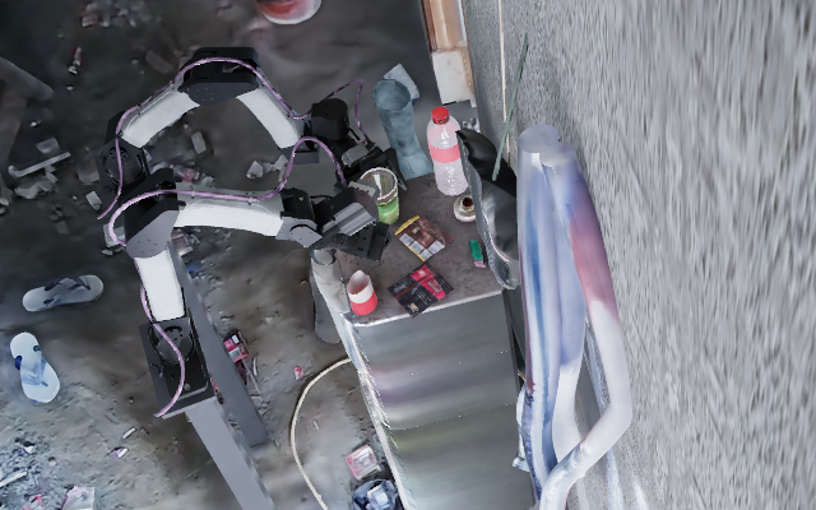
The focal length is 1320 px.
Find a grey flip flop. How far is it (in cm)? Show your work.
Position in the image: (51, 293)
Endpoints: (22, 297), (103, 288)
Apparent size = √((103 − 22)² + (297 − 288)²) = 81 px
True size ≈ 25.1 cm
Depth = focal length × true size ÷ apparent size = 1320 × 25.1 ÷ 81 = 409.0 cm
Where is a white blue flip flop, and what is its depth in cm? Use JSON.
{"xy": [38, 379], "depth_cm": 375.5}
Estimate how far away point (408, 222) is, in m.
2.551
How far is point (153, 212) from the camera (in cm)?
206.4
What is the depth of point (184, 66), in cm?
247.3
